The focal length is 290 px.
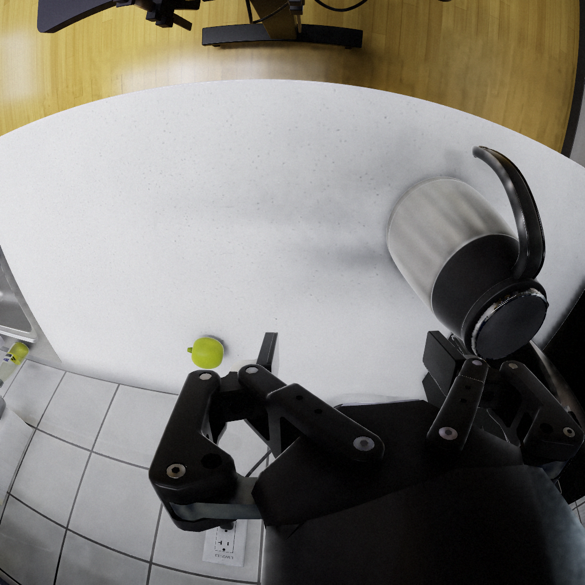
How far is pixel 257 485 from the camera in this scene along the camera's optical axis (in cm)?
6.4

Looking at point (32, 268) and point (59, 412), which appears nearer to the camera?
point (32, 268)

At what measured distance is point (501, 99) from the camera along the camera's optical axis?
2.723 ft

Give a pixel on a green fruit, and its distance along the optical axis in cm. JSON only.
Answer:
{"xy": [208, 349], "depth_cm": 46.2}

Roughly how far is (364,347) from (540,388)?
0.426m

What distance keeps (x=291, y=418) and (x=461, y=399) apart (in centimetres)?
5.7

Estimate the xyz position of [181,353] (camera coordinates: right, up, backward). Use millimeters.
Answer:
(-219, -120, -533)

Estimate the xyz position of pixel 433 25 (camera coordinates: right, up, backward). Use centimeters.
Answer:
(55.8, 105.6, -69.0)

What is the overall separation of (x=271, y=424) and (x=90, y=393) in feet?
2.459

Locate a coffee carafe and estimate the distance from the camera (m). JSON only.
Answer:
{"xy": [427, 237], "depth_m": 0.263}

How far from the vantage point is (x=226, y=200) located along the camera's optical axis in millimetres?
345

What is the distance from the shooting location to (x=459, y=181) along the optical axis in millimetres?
290

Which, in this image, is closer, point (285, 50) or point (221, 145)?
point (221, 145)

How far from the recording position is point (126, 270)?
1.360ft

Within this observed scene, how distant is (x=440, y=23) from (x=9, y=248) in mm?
1559

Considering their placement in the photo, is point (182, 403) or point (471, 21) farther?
point (471, 21)

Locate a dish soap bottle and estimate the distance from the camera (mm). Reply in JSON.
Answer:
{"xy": [5, 365], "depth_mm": 494}

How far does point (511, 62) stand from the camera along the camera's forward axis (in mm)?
708

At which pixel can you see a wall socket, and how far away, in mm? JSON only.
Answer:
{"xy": [220, 548], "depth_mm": 362}

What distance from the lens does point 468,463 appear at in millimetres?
61

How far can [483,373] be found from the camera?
9.9cm
